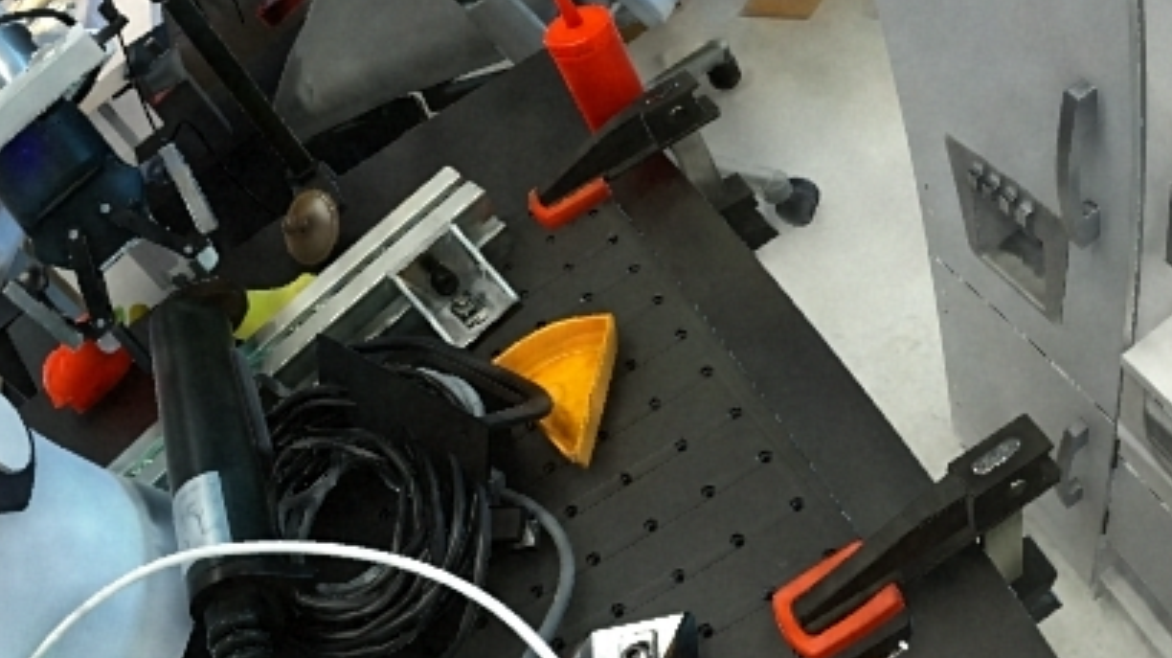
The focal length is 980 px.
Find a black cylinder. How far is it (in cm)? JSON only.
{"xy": [216, 475], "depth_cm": 39.4}
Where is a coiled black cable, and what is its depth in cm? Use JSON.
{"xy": [463, 544], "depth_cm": 36.6}
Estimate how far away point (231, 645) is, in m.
0.349
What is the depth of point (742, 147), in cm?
153.8
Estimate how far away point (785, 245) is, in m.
1.375
